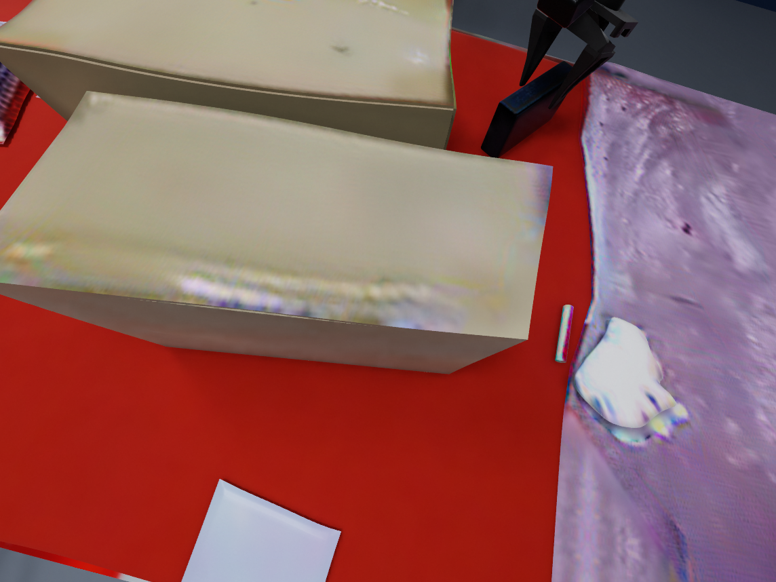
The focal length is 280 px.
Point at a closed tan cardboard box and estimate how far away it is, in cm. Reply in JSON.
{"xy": [212, 222], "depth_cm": 17.0}
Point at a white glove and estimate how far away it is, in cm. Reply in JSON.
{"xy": [623, 382], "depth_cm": 32.4}
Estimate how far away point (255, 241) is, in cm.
16.9
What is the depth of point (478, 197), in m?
0.192
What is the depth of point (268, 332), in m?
0.202
